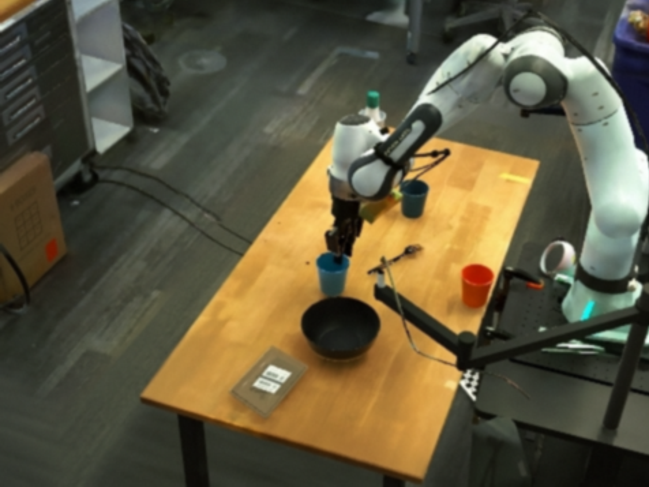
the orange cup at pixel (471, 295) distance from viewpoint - 2.16m
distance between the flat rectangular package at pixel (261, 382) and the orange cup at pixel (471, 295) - 0.53m
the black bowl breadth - 0.17m
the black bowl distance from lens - 2.10m
